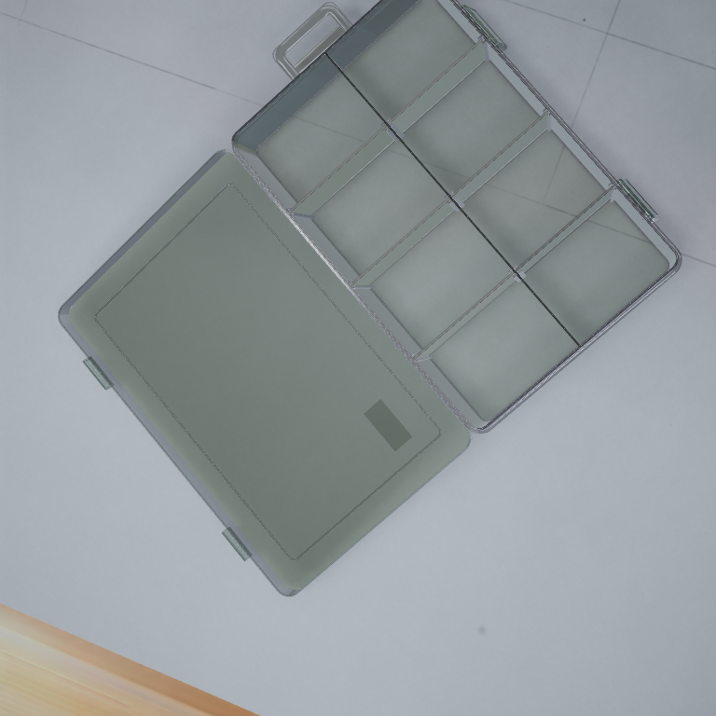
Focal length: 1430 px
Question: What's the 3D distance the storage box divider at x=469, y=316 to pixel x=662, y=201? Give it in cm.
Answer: ~11 cm

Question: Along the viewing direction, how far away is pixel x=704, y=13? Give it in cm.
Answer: It's roughly 71 cm from the lens.

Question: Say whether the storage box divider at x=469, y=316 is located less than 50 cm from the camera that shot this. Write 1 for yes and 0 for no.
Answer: 0

